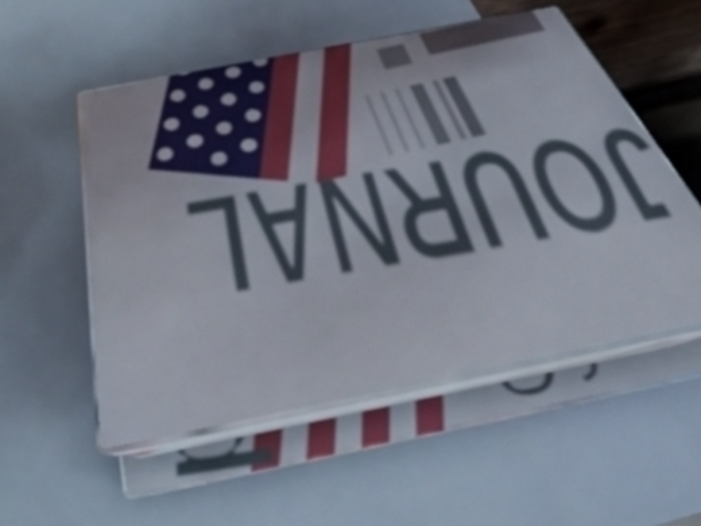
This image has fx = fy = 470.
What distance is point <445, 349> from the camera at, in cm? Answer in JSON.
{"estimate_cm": 12.5}
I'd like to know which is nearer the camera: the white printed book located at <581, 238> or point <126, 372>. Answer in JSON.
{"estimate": "point <126, 372>"}
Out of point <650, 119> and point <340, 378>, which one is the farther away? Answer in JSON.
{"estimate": "point <650, 119>"}
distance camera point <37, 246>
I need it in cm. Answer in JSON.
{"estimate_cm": 18.7}
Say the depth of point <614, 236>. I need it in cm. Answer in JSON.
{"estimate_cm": 14.6}
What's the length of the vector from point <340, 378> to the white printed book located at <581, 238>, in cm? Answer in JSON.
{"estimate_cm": 7.7}
